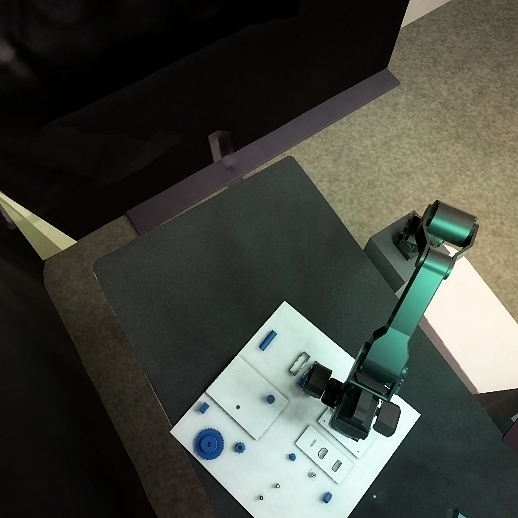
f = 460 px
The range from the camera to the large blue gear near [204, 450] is 95.4 centimetres.
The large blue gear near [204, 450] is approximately 6.0 centimetres in width.
